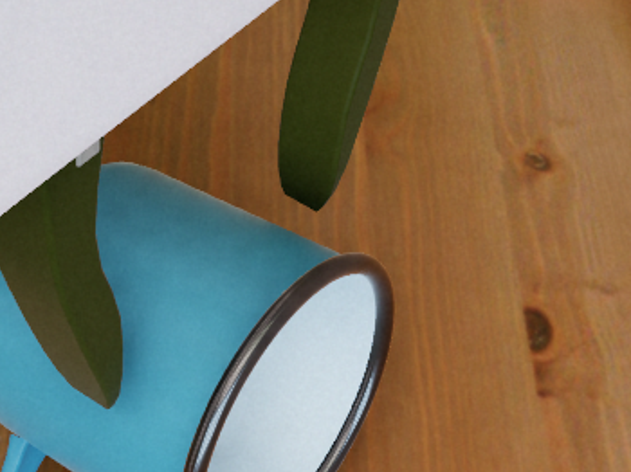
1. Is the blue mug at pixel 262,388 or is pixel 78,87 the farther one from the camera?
the blue mug at pixel 262,388
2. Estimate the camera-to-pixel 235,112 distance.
~52.7 cm
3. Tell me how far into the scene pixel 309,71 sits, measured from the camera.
~37.5 cm
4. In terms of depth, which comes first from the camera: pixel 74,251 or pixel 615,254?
pixel 74,251
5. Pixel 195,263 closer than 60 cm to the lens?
yep
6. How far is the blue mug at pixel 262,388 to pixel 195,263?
~7.7 cm
